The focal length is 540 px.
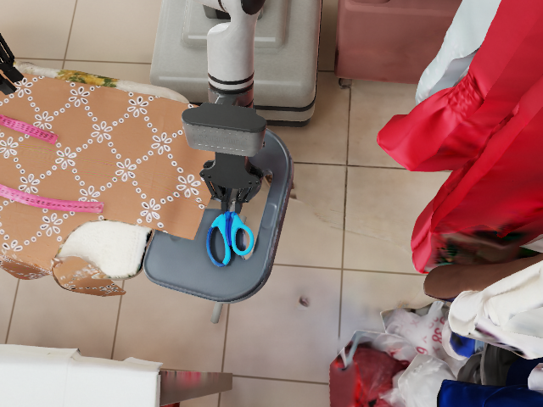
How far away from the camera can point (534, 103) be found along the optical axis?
521mm

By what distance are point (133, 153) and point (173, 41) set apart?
847mm

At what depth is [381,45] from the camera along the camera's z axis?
1.54 metres

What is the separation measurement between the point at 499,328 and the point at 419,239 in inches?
17.83

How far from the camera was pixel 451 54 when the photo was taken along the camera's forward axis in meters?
0.62

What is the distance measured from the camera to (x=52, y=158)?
0.87 m

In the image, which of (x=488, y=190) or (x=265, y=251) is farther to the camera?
(x=265, y=251)

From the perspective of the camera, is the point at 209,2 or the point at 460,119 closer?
the point at 209,2

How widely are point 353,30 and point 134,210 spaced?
92.7 cm

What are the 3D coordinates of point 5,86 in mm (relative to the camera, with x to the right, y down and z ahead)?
(-366, -160, 736)

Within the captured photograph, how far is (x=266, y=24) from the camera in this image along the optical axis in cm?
154.9

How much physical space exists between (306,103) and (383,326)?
0.70 metres

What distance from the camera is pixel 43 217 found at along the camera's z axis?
2.767 ft

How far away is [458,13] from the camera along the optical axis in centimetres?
57.7

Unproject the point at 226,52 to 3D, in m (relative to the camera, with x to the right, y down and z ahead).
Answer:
(-0.053, -0.176, 0.625)

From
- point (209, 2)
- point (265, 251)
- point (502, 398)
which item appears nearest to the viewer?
point (209, 2)

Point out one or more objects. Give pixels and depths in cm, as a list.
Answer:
- ironing board cover (125,240): 81.7 cm
- blue handled scissors (229,226): 81.3 cm
- pink measuring tape (87,206): 83.7 cm

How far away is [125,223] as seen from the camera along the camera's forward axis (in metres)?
0.83
